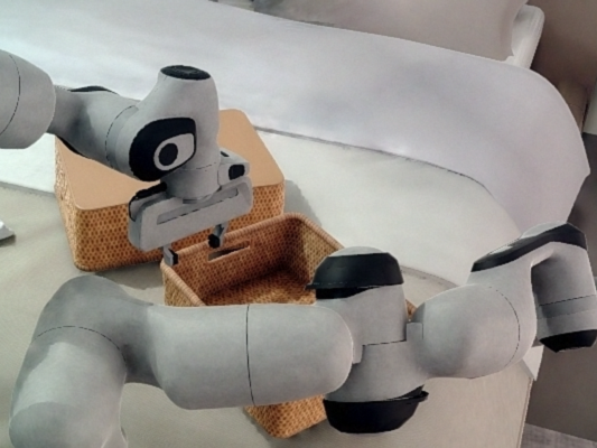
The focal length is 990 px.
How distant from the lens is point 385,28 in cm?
284.3

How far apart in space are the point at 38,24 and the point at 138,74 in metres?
0.367

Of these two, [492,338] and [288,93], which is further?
[288,93]

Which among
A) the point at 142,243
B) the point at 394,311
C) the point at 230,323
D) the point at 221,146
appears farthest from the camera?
the point at 221,146

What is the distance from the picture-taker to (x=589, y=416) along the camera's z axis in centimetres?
227.7

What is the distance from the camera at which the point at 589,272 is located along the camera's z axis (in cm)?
138.1

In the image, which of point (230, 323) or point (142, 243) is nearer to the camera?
point (230, 323)

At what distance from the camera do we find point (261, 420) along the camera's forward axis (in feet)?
4.897

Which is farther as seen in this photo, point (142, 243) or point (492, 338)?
point (142, 243)

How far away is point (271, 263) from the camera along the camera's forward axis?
1.797 metres

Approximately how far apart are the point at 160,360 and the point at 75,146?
0.421 m

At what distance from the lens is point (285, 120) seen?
7.505 ft

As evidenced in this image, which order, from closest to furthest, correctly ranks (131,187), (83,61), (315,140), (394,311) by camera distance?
(394,311) < (131,187) < (315,140) < (83,61)

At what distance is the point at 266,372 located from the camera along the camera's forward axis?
1021 mm

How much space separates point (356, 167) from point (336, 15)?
0.863 metres

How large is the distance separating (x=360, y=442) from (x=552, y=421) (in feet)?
2.852

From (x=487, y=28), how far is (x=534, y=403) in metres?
1.125

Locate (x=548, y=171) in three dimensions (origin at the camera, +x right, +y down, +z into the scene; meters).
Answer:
(0.609, -0.127, 2.409)

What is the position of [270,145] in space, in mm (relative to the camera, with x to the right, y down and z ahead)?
(-63, -177, 2219)

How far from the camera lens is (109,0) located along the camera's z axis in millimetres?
2682

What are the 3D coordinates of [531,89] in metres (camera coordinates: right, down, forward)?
(0.592, -0.343, 2.511)

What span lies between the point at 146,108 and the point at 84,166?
1.807 feet

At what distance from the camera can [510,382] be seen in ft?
6.220
